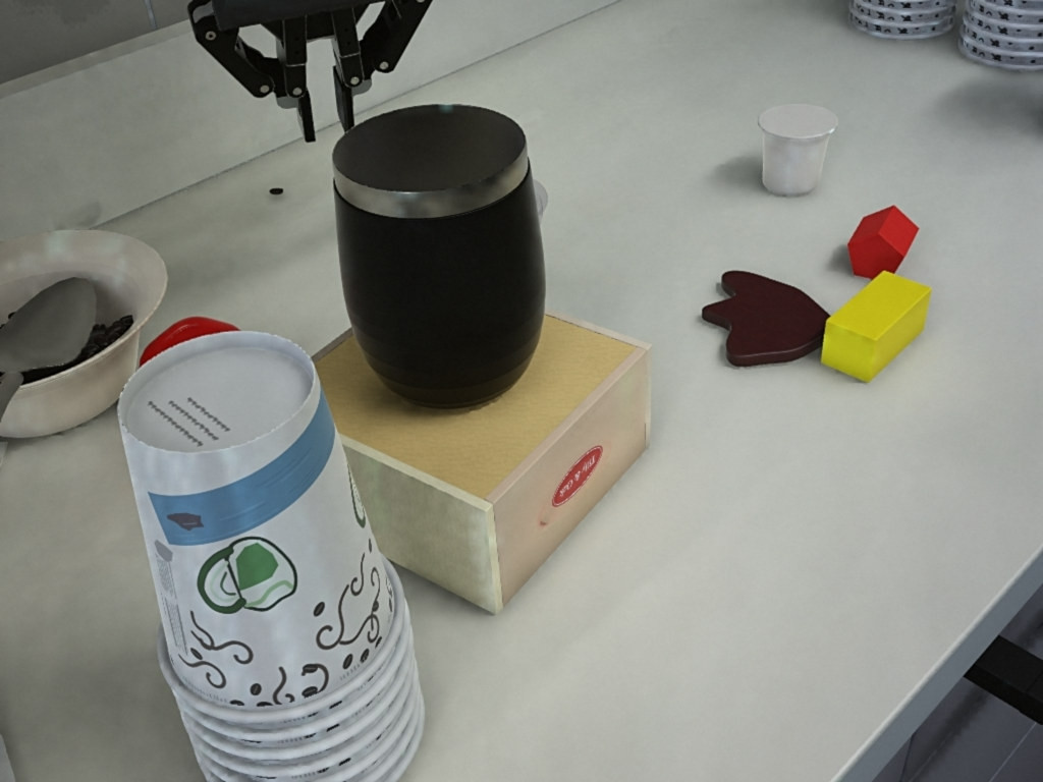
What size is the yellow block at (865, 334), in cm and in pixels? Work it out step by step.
Actual size: about 6.7 cm
Edges: (831, 367), (919, 283)
Size in pixels = sqrt((919 - 831)^2 + (367 - 283)^2) = 122 px
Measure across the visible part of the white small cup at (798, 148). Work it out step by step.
Actual size: about 6.0 cm
Edges: (798, 103), (798, 194)
Size in pixels = 194 - 103 = 91 px
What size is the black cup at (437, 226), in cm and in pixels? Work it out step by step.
Actual size: about 12.9 cm
Edges: (422, 105), (460, 408)
Size in pixels = sqrt((460 - 422)^2 + (408 - 105)^2) = 305 px
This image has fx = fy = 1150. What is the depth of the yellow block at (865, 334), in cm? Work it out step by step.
Depth = focal length * actual size / size in pixels = 1150 * 6.7 / 122 = 63.2 cm
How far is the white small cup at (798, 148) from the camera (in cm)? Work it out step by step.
Depth = focal length * actual size / size in pixels = 1150 * 6.0 / 91 = 75.8 cm
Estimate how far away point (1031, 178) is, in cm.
75.2
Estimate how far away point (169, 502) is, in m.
0.332
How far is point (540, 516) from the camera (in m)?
0.491
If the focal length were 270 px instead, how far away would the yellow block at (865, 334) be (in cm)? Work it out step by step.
Depth = focal length * actual size / size in pixels = 270 * 6.7 / 122 = 14.8 cm
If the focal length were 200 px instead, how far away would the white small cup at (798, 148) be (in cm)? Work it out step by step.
Depth = focal length * actual size / size in pixels = 200 * 6.0 / 91 = 13.2 cm
